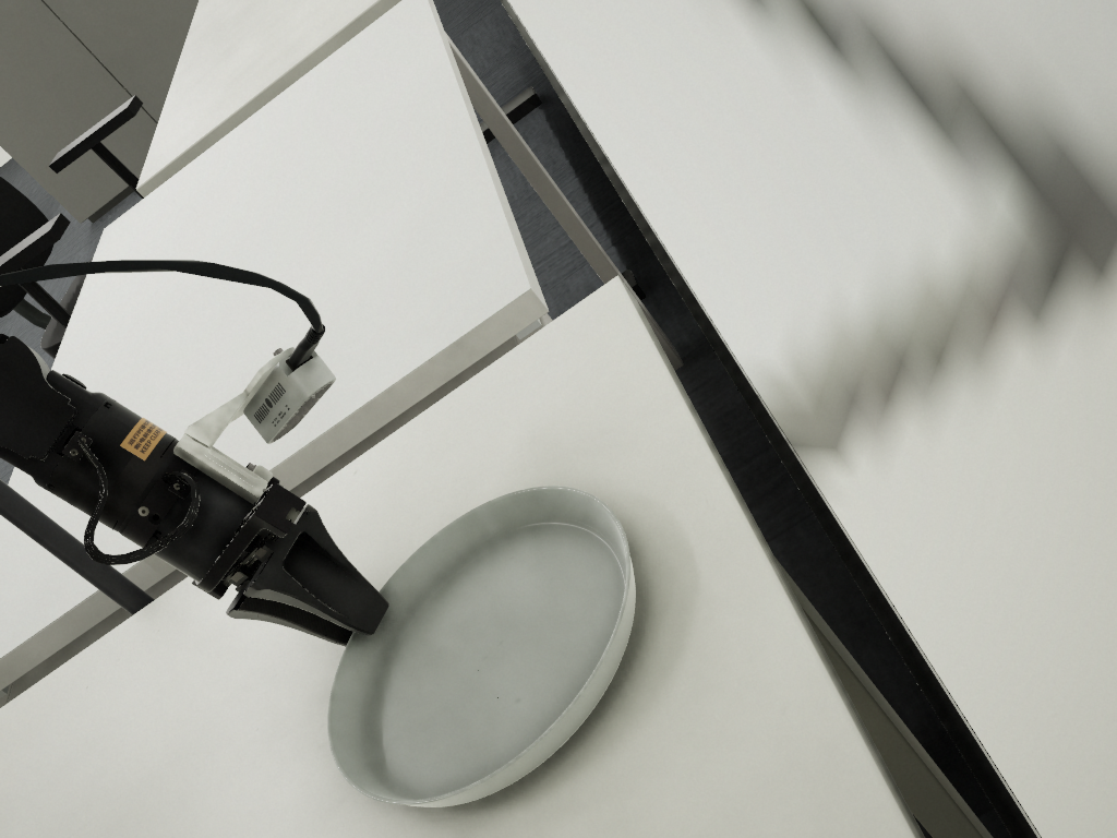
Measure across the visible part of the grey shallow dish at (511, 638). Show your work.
Physical size: about 18.4 cm
Edge pixels: (351, 785), (618, 518)
Size in the image = sqrt((618 - 351)^2 + (785 - 518)^2) = 378 px
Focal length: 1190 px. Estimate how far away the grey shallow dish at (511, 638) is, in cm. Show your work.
Depth = focal length * physical size / size in the image = 1190 * 18.4 / 378 = 57.9 cm
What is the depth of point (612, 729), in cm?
52.7
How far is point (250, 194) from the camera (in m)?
1.45
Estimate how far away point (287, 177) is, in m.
1.41
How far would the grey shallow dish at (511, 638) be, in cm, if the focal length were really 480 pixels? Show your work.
Depth = focal length * physical size / size in the image = 480 * 18.4 / 378 = 23.4 cm
